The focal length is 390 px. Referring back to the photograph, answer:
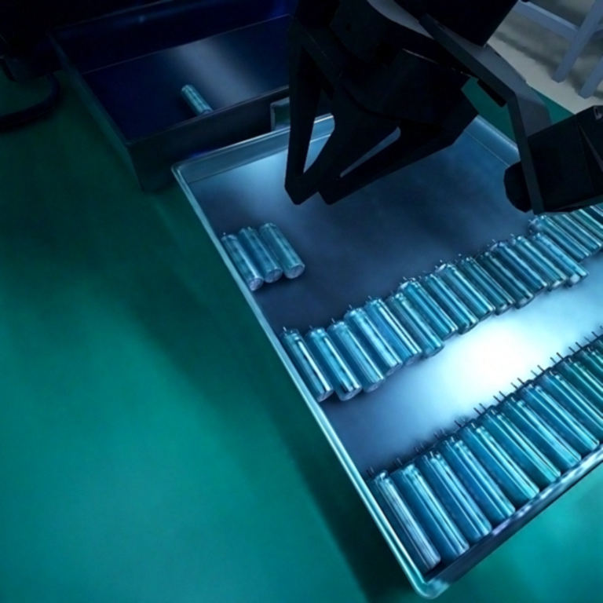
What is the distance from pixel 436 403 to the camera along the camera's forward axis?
0.21 metres

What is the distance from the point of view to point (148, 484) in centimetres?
19.0

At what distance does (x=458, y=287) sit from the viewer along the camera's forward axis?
0.24m

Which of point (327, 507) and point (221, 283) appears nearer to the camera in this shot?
point (327, 507)

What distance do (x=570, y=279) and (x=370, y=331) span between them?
0.14m

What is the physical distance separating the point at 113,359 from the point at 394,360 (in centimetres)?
15.7

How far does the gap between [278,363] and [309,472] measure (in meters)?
0.06

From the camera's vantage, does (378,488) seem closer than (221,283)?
Yes

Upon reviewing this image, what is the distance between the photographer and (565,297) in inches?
9.92

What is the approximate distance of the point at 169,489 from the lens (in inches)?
7.43

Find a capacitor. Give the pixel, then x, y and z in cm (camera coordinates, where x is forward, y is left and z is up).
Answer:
(280,246), at (24.9, 1.3, 3.5)

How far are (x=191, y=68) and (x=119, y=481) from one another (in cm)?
36.6

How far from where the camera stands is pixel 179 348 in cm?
22.8

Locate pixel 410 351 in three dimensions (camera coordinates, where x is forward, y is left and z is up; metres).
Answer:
(0.213, -0.059, -0.027)

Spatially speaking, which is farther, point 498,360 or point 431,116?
point 498,360

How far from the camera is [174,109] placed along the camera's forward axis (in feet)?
1.13

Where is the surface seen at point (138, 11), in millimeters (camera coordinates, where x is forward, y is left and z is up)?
(361, 149, 266)

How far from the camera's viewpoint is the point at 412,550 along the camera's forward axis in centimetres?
16.5
